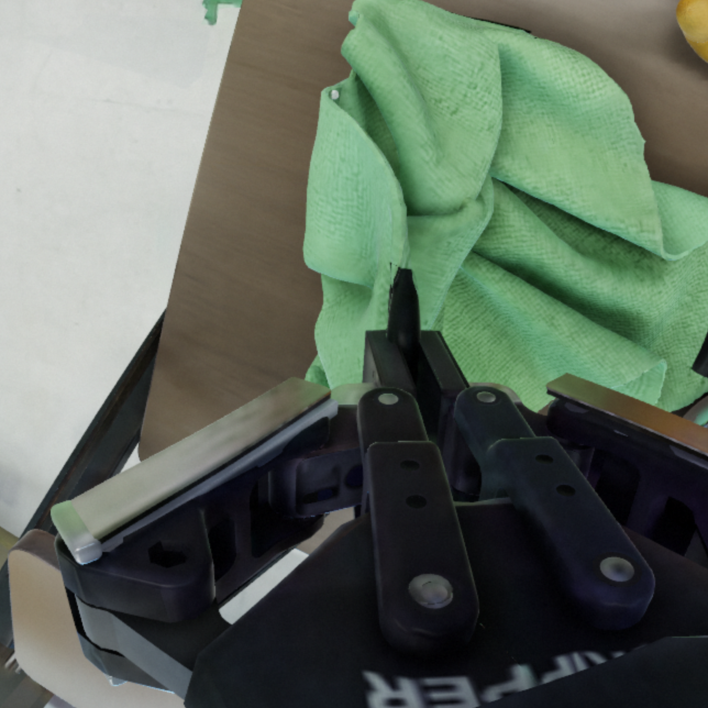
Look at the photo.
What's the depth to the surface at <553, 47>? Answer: 21.5 cm
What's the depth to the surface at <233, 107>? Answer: 27.6 cm
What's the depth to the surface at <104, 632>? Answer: 8.3 cm
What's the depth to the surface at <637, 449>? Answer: 11.4 cm
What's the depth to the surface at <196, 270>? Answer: 31.9 cm
